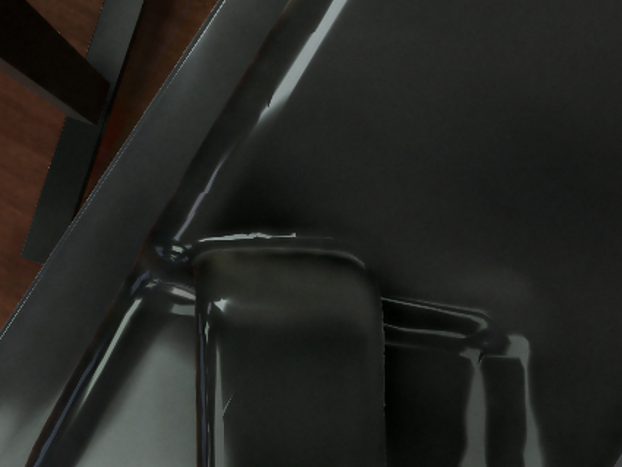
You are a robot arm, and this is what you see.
Q: Which sits in front relative to the camera, the point at <43, 85> or the point at <9, 264>?
A: The point at <43, 85>
Q: So how far is the point at <223, 95> from the point at <220, 416> in m?
A: 0.080 meters
Q: Depth to the point at <5, 314>, please. Measure in m.
A: 1.108 meters
Q: How far does the camera sit from the point at <46, 128> in m?
A: 1.126 meters
Q: Let me know the depth of the point at <223, 95>. Measure in m.
A: 0.128 meters
Q: How far are the point at <43, 85> and the point at <5, 314> from each other in m?
A: 0.509 meters
